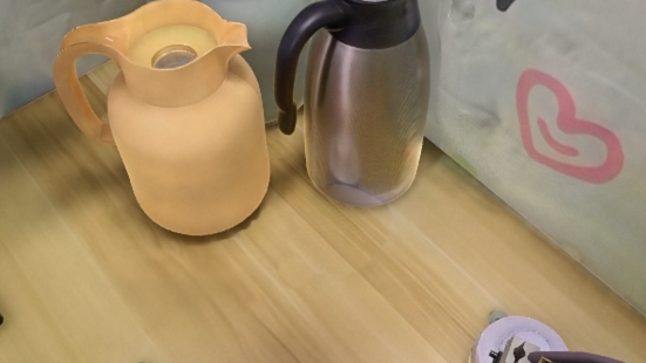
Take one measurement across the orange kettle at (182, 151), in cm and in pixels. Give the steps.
True size ≈ 24.4 cm
Opposite edges: (135, 10), (211, 235)
Size in the image = sqrt((211 - 135)^2 + (235 - 10)^2) = 237 px
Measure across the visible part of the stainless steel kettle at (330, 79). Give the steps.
True size ≈ 15.4 cm
Opposite edges: (273, 79), (430, 80)
Size in the image = sqrt((430 - 273)^2 + (80 - 79)^2) = 157 px
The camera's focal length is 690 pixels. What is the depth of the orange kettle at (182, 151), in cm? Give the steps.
Distance from the camera = focal length * true size / size in the image = 690 * 24.4 / 237 = 71.0 cm
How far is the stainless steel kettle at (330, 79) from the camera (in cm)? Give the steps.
Distance from the camera = focal length * true size / size in the image = 690 * 15.4 / 157 = 67.7 cm
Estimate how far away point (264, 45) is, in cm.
74.5
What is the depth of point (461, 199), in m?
0.787
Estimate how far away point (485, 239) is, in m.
0.755
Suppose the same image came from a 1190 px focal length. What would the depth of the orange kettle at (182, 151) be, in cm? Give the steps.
Distance from the camera = focal length * true size / size in the image = 1190 * 24.4 / 237 = 122.5 cm
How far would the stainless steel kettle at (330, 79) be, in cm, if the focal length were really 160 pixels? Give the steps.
Distance from the camera = focal length * true size / size in the image = 160 * 15.4 / 157 = 15.7 cm
